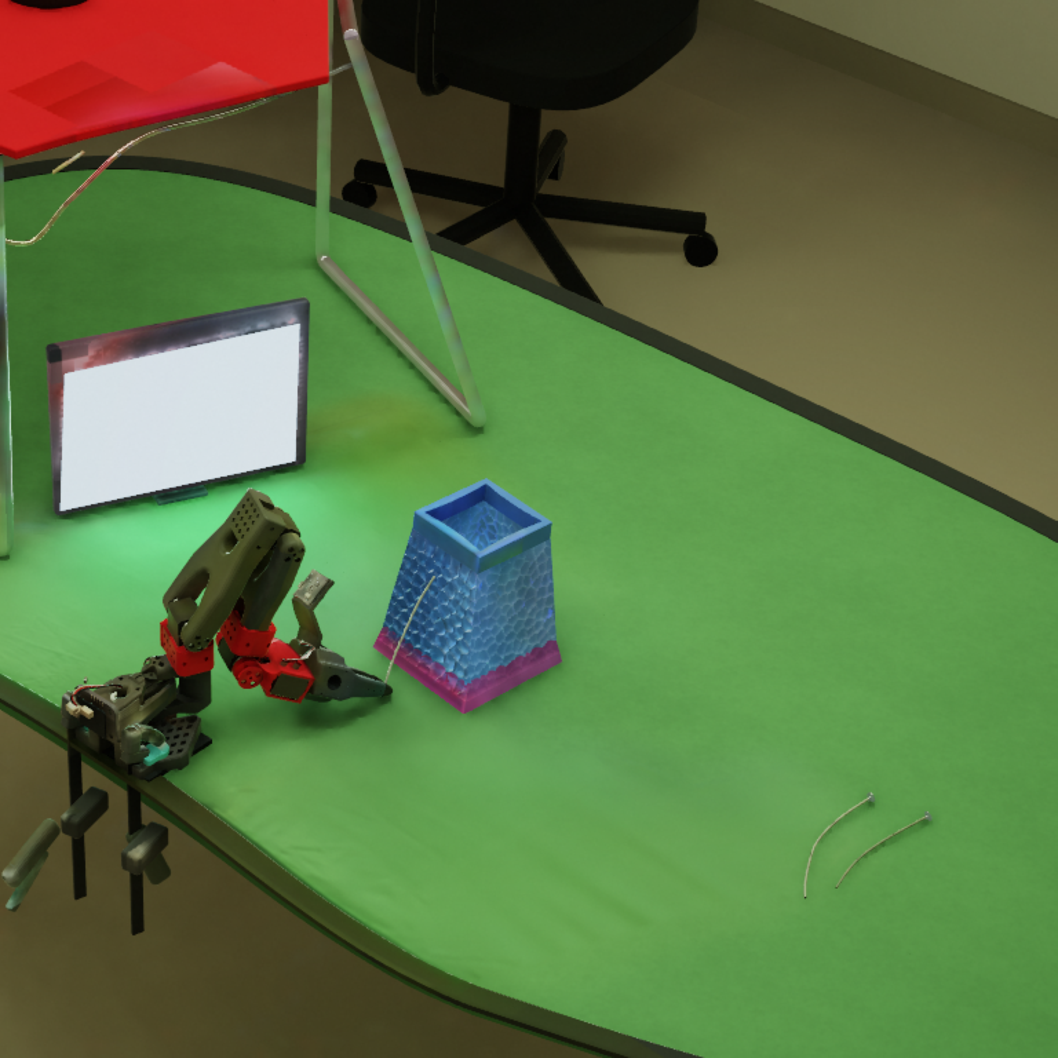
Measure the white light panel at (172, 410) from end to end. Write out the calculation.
Actual size ≈ 26.8 cm
Opposite edges: (49, 433), (306, 387)
Size in the image = √((306 − 49)² + (433 − 387)²) = 261 px
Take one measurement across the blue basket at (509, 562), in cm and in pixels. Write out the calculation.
Actual size ≈ 20.2 cm
Opposite edges: (451, 705), (516, 497)
Size in the image = √((516 − 451)² + (705 − 497)²) = 218 px
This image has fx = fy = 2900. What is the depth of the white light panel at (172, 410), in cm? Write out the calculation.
Distance = focal length × actual size ÷ size in the image = 2900 × 26.8 ÷ 261 = 297.8 cm
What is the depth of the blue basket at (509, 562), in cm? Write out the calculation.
Distance = focal length × actual size ÷ size in the image = 2900 × 20.2 ÷ 218 = 268.7 cm
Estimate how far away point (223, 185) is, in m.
3.48
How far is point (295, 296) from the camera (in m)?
3.27
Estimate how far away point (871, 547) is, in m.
2.94
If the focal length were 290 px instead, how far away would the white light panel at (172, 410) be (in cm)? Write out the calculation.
Distance = focal length × actual size ÷ size in the image = 290 × 26.8 ÷ 261 = 29.8 cm
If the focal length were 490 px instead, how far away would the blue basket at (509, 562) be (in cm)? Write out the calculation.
Distance = focal length × actual size ÷ size in the image = 490 × 20.2 ÷ 218 = 45.4 cm
